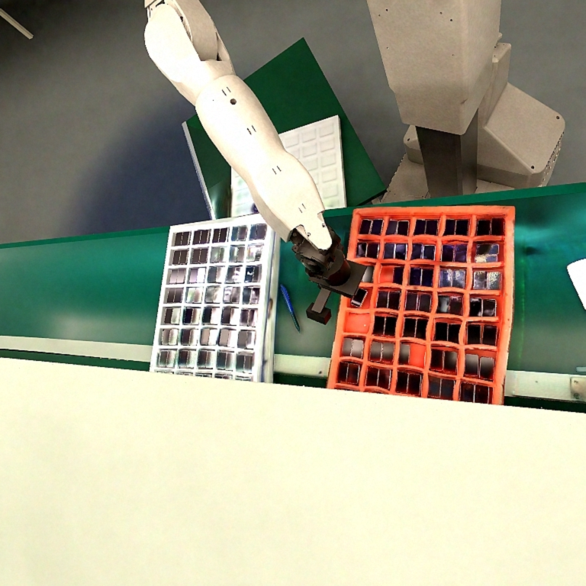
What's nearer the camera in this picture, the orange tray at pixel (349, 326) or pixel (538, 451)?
pixel (538, 451)

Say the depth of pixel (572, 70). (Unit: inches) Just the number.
63.8

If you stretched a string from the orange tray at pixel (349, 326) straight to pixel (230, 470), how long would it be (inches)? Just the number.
24.1

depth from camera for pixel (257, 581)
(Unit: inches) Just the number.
11.9

